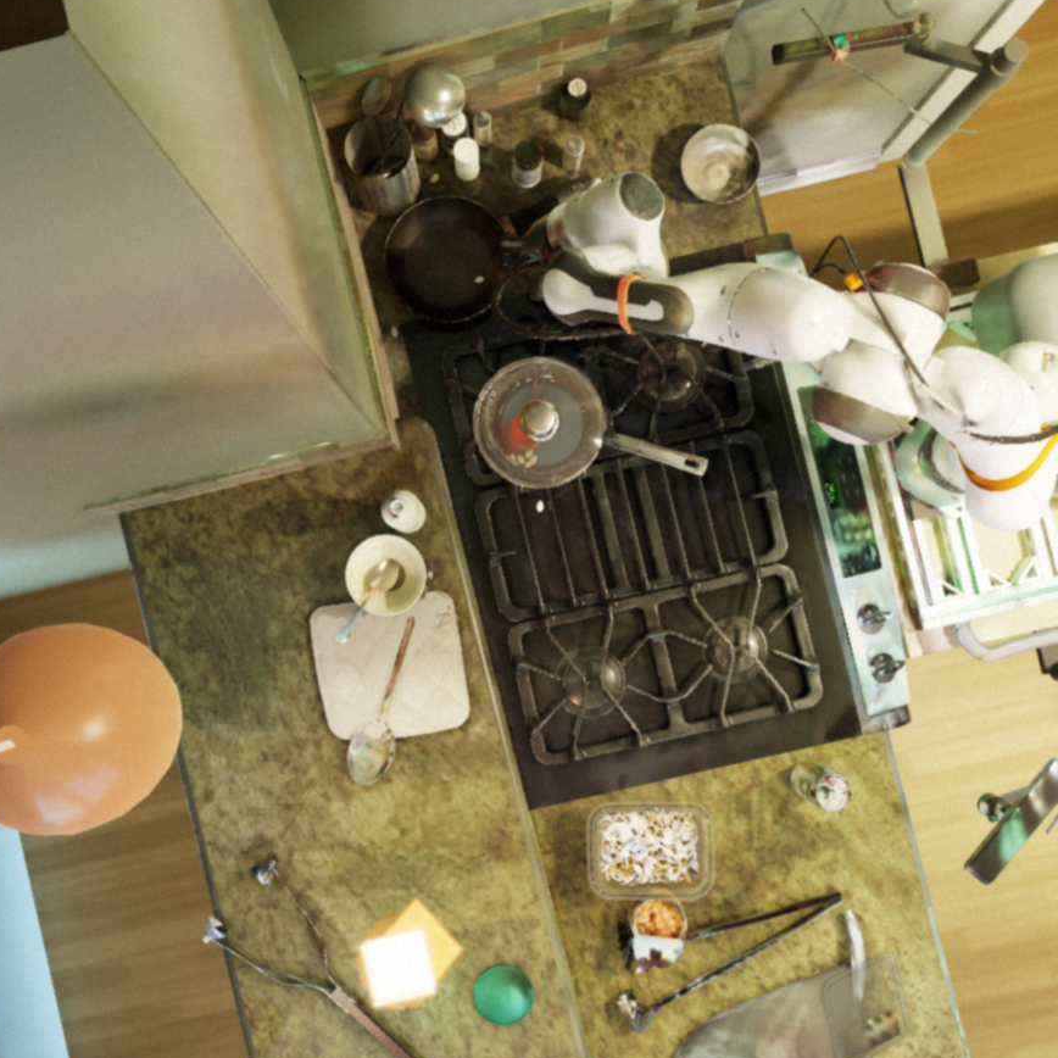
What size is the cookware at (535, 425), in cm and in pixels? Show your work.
Physical span ≈ 19.3 cm
Edge pixels: (492, 469), (586, 375)
Span in pixels = √((586 - 492)² + (469 - 375)²) = 133 px
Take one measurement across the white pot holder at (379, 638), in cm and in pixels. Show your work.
Physical span ≈ 21.3 cm
Edge pixels: (317, 677), (462, 658)
Span in pixels = √((462 - 317)² + (677 - 658)²) = 146 px
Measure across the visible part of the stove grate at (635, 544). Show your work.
Physical span ≈ 21.0 cm
Edge pixels: (615, 458), (647, 592)
Span in pixels = √((647 - 615)² + (592 - 458)²) = 138 px
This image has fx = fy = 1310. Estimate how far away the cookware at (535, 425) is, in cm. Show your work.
Depth = focal length · physical span / span in pixels = 1310 · 19.3 / 133 = 190.1 cm
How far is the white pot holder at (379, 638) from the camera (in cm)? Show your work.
Depth = focal length · physical span / span in pixels = 1310 · 21.3 / 146 = 191.1 cm
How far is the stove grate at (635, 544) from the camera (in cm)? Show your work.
Depth = focal length · physical span / span in pixels = 1310 · 21.0 / 138 = 199.3 cm
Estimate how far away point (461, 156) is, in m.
2.001
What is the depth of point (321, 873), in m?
1.895
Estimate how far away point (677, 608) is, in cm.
204.7
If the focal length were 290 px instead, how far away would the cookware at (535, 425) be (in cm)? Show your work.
Depth = focal length · physical span / span in pixels = 290 · 19.3 / 133 = 42.1 cm
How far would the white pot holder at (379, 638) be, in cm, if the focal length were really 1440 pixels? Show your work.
Depth = focal length · physical span / span in pixels = 1440 · 21.3 / 146 = 210.1 cm
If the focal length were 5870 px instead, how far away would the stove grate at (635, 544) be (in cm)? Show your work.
Depth = focal length · physical span / span in pixels = 5870 · 21.0 / 138 = 893.3 cm
